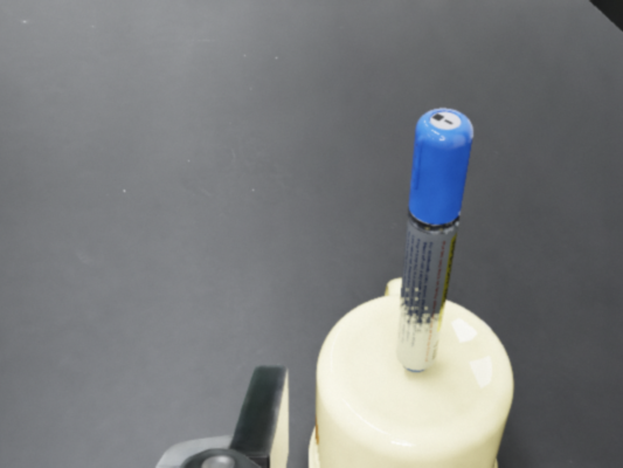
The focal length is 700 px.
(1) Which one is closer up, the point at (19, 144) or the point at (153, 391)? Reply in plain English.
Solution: It's the point at (153, 391).
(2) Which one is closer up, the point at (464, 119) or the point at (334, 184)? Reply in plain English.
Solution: It's the point at (464, 119).
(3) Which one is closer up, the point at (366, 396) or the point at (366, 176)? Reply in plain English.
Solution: It's the point at (366, 396).
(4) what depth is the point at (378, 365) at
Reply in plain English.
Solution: Somewhere near 0.306m.
